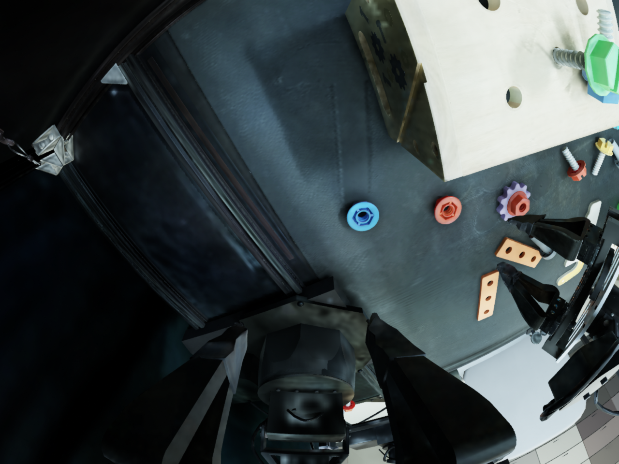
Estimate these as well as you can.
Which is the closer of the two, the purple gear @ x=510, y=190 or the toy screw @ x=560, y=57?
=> The toy screw.
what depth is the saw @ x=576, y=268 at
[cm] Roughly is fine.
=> 34 centimeters.
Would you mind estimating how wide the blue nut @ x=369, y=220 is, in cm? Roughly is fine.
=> 3 centimeters.
